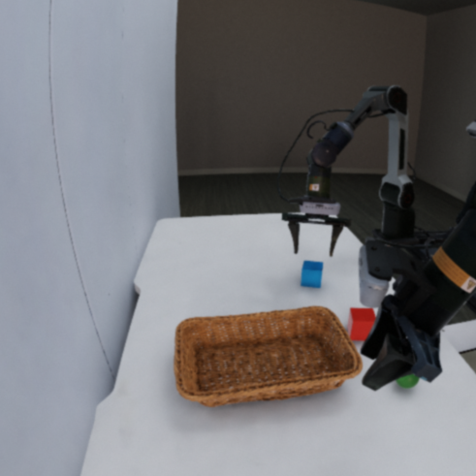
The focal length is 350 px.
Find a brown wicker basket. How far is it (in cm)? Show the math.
Location: (189, 368)
Endpoints: (173, 365), (355, 347)
Apparent size = √((355 − 173)² + (365 − 347)²) = 183 px
Actual size ≈ 30.0 cm
Distance from the camera = focal length × actual size / apparent size = 350 × 30.0 / 183 = 57.4 cm
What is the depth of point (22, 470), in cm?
23.9
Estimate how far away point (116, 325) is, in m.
0.702
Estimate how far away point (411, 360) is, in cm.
31.6
